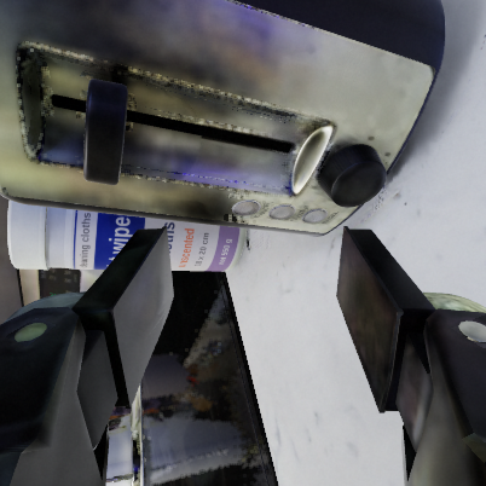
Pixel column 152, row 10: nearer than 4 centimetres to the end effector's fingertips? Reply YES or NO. NO
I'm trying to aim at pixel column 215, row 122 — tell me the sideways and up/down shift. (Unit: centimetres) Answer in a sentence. The in-plane displacement between the gripper axis and pixel column 215, row 122 amounts to 1.6 centimetres to the left and 3.2 centimetres up.
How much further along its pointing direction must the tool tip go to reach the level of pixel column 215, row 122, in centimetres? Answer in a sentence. Projected onto the approach axis, the distance from the fingertips to pixel column 215, row 122 comes to 5.8 centimetres.
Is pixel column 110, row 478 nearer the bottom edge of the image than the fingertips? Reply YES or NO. YES.
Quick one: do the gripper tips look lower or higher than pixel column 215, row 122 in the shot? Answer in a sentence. In the shot, the gripper tips appear lower than pixel column 215, row 122.
